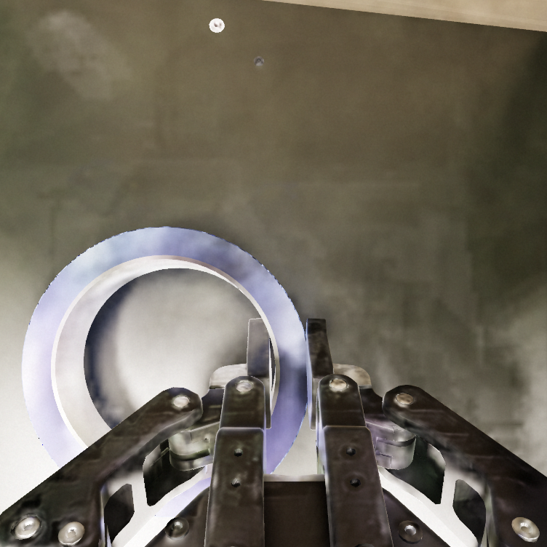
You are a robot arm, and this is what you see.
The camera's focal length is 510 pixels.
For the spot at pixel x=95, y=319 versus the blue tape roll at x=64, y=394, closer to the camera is the blue tape roll at x=64, y=394.
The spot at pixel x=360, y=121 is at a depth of 23.7 cm.
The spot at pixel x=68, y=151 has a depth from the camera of 23.4 cm.
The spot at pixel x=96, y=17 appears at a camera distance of 24.6 cm.
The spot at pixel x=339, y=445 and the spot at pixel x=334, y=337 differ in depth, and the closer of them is the spot at pixel x=339, y=445.
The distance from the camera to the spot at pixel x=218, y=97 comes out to 23.9 cm.
